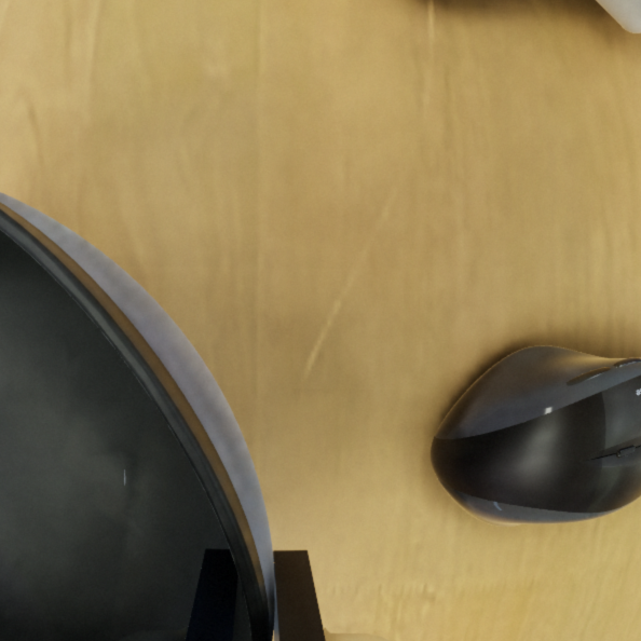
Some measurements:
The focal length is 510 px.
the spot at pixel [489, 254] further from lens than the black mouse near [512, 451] yes
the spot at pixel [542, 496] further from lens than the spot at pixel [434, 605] no
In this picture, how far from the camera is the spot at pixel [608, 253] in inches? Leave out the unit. 7.2
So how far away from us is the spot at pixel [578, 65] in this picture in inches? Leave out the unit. 7.0
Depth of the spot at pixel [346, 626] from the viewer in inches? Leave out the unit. 7.9
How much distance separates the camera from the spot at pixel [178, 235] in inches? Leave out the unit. 7.4
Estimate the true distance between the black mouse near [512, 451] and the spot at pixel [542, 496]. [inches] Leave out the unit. 0.8
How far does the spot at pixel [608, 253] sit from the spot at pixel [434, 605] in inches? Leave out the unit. 6.4
